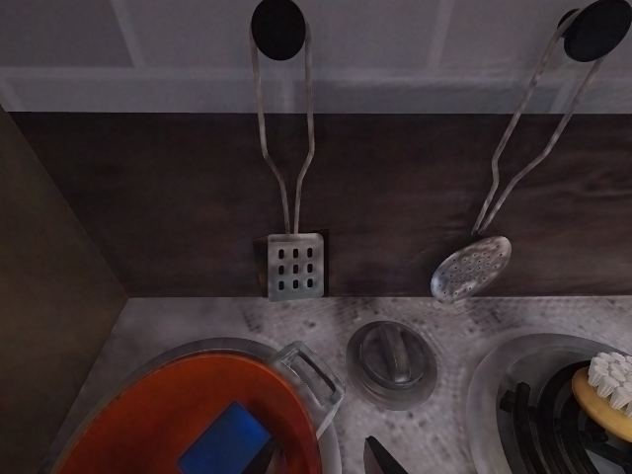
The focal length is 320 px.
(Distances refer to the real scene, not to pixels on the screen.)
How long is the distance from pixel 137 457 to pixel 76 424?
0.06 m

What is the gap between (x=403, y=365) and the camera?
0.560 feet

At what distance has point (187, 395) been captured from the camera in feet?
0.46

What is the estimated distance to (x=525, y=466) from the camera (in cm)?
14.3

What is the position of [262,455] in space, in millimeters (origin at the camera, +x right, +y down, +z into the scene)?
(-15, 59, 86)

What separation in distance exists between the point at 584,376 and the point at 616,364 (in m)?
0.01

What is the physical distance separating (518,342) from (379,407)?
9.5cm

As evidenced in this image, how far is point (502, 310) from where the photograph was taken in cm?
22.0

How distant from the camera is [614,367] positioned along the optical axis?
0.15 m

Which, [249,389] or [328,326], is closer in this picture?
[249,389]

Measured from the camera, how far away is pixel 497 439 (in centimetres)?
15.3

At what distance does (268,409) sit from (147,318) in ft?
0.38

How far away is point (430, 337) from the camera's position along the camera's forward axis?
0.672 ft

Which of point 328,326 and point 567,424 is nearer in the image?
point 567,424

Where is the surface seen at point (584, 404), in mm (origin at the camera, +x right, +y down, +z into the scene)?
(125, 78, 147)

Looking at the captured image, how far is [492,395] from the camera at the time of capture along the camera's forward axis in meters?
0.17

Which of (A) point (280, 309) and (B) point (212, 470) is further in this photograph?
(A) point (280, 309)

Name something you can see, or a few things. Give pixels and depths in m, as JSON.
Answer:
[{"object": "stove knob", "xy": [404, 358], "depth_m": 0.172}, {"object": "hanging metal skimmer", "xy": [447, 265], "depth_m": 0.176}, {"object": "hanging slotted turner", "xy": [296, 239], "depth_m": 0.173}]
